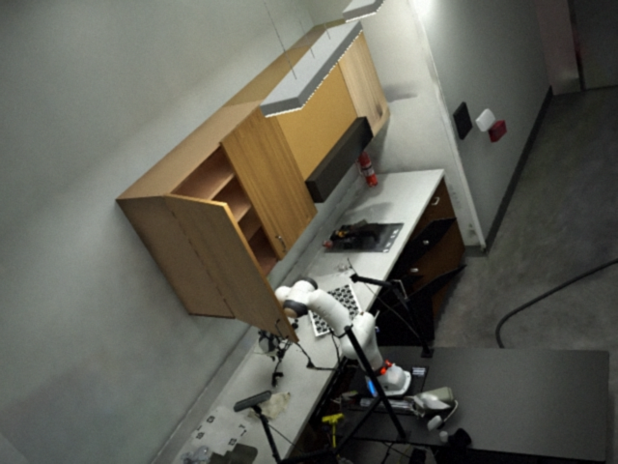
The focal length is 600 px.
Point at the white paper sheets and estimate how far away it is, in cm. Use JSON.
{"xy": [228, 430], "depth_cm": 310.0}
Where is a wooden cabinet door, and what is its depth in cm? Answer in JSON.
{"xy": [233, 260], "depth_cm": 257.2}
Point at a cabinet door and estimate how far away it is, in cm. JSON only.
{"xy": [294, 204], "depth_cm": 340.2}
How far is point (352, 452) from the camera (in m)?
3.765
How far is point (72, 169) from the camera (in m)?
2.654
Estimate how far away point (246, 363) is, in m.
3.485
